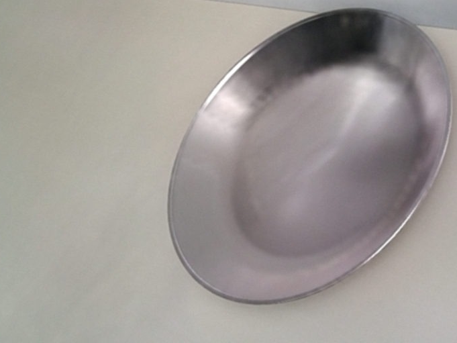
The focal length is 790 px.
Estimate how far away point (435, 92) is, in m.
0.435
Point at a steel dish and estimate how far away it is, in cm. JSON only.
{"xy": [278, 192], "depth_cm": 48.0}
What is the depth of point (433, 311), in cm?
38.5
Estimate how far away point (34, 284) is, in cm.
56.9
